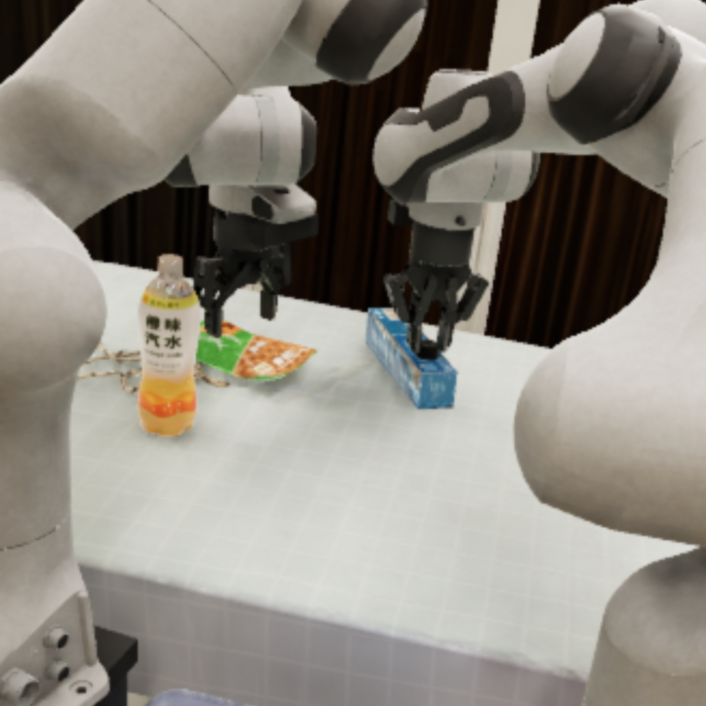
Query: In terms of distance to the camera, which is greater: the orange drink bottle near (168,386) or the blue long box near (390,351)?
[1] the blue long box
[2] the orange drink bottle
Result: 1
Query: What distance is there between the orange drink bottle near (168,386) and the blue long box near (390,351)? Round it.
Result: 0.3 m.
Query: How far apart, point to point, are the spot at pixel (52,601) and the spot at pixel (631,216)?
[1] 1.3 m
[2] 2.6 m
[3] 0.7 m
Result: 1
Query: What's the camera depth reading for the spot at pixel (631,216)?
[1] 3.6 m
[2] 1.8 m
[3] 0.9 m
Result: 2
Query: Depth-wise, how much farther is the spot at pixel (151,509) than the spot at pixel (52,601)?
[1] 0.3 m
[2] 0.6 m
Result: 1
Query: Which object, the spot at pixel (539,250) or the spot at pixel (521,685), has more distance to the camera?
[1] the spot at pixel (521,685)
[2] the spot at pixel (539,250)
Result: 2
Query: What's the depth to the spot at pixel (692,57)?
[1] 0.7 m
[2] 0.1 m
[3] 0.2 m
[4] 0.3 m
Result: 1
